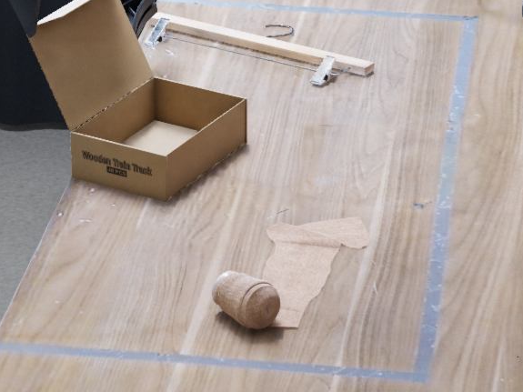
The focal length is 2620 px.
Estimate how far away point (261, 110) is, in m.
3.497
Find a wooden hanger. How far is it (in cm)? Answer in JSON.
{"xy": [317, 78], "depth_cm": 356.5}
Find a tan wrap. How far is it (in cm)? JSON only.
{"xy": [289, 304], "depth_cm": 299.8}
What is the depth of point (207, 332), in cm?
294.6
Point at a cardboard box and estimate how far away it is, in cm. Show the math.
Position in the image: (180, 138)
Endpoints: (62, 6), (192, 182)
Size in pixels = √((192 - 62)² + (182 - 6)²) = 219 px
Actual size ≈ 27.6 cm
Depth = focal length × actual size / size in pixels = 2620 × 27.6 / 219 = 330.2 cm
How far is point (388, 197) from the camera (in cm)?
324.9
